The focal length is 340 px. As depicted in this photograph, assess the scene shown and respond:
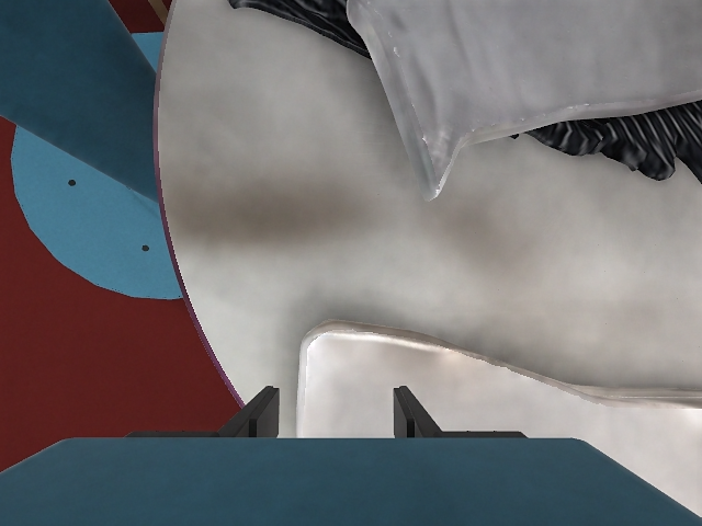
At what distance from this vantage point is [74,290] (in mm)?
905

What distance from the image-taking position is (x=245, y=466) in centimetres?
7.1

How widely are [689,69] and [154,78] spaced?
21.55 inches

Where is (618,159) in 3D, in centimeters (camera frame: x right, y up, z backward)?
(25.7, 10.0, -32.3)

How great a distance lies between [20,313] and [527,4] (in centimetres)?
123.0

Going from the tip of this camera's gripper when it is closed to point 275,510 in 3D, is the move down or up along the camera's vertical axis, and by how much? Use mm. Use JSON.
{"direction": "up", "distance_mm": 31}

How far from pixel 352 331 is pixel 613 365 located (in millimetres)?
258

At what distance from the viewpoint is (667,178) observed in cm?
32.8

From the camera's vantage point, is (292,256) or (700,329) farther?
(700,329)

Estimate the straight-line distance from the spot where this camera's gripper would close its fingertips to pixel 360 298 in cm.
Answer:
12.0

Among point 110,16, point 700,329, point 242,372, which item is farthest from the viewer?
point 700,329

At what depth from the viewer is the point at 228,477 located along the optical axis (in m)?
0.067

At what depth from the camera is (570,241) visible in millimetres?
313

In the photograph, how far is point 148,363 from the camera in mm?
926

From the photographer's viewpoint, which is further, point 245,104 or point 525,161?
point 525,161

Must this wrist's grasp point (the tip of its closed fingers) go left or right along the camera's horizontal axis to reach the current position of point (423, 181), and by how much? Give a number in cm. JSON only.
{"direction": "right", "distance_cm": 6.1}

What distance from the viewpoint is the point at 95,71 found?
1.088ft

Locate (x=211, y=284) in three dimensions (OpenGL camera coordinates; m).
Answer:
(-0.108, -0.016, -0.259)

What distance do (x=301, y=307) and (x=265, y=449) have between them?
192 mm

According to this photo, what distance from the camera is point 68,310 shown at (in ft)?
2.953

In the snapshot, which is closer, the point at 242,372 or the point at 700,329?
the point at 242,372

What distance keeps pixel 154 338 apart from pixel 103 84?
0.760 metres

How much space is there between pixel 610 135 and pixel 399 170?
0.199m

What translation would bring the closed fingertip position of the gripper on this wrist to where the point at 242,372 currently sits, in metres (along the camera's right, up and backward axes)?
(-0.076, -0.011, -0.092)

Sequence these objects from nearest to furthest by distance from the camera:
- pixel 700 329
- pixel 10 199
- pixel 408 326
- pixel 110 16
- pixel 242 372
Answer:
pixel 242 372, pixel 408 326, pixel 110 16, pixel 700 329, pixel 10 199

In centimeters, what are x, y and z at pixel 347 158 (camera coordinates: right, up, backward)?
(-0.3, 8.8, -28.2)

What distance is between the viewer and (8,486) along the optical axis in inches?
2.53
